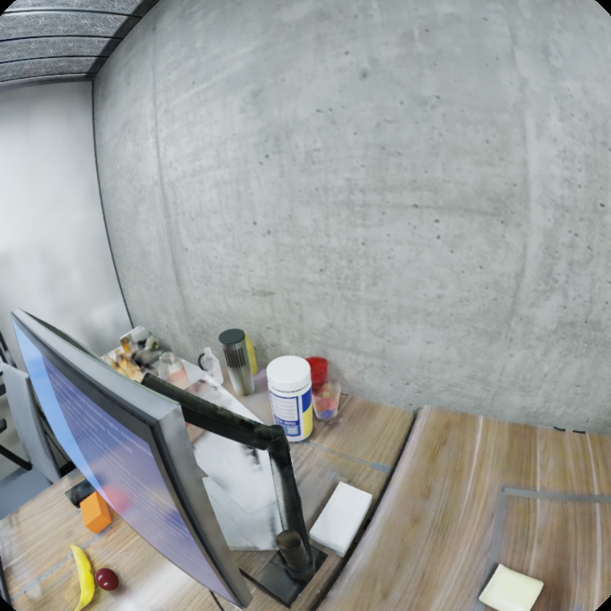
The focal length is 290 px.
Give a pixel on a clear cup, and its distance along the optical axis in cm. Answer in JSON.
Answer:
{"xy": [327, 412], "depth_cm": 74.6}

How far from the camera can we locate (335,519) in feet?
1.471

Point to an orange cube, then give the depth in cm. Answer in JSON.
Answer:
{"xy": [99, 508], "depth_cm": 42.4}

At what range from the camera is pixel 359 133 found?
563mm

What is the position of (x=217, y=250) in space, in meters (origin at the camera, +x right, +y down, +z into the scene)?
(-0.301, -0.190, 0.952)

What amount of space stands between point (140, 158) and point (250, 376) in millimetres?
1046

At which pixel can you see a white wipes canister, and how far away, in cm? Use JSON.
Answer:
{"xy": [294, 400], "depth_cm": 63.6}

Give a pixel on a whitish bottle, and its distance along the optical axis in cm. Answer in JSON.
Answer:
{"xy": [214, 376], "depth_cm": 92.2}

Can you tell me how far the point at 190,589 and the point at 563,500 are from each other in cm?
78.3

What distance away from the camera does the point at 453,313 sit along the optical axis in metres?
0.609

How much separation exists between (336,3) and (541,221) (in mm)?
688

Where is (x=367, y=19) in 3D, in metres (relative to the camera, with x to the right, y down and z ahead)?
(0.142, -0.649, 0.419)

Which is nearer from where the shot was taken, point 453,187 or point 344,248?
point 453,187

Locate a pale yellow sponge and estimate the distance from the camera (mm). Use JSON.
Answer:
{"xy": [500, 570], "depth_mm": 264}

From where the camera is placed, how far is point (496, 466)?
0.489 m

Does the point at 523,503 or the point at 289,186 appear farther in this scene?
the point at 289,186

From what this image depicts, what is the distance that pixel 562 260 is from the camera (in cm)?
42.5

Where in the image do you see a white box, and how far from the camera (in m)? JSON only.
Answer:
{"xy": [340, 533], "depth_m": 0.419}

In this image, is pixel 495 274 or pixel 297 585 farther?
pixel 495 274

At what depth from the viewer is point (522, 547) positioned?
29.5cm

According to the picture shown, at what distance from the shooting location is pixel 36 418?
66.3cm

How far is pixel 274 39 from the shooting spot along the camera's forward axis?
0.543 m

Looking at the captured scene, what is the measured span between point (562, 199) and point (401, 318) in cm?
47.1
